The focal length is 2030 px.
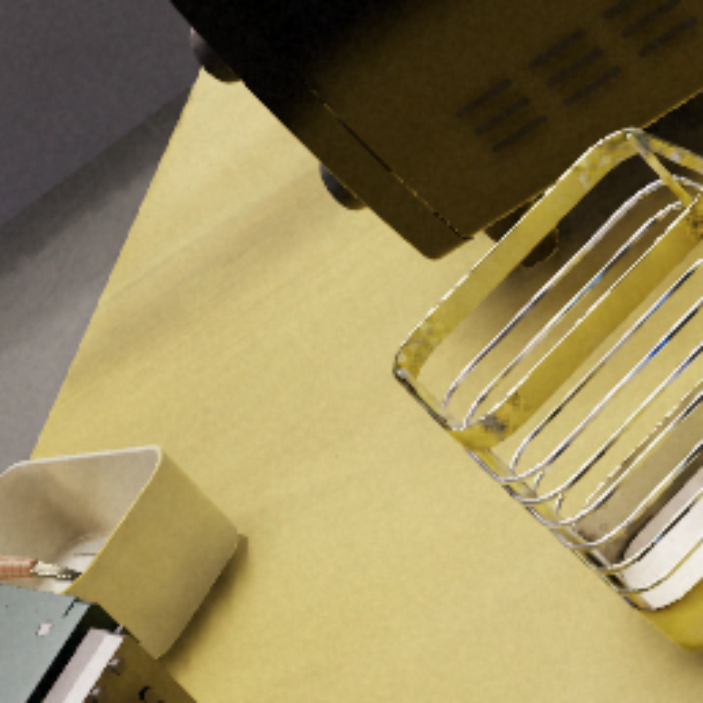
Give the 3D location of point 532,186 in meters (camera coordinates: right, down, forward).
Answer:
(0.069, -0.062, 0.765)

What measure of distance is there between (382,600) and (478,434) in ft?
0.66

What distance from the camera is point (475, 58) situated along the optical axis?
0.73 meters

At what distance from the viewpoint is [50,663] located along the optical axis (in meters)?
0.49

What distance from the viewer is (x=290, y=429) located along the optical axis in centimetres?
86.2

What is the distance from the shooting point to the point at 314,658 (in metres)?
0.71

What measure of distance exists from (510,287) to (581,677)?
9.59 inches

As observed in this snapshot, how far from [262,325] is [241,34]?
0.820ft

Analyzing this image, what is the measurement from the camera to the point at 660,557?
0.59 m

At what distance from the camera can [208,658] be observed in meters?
0.77

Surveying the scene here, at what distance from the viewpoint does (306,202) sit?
1046 mm

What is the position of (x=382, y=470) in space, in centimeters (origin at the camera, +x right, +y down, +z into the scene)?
(1.2, 4.5, 77.4)

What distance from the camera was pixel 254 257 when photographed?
1.04m

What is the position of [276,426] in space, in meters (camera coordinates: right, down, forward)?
(-0.031, 0.032, 0.874)

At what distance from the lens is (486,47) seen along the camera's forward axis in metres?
0.72
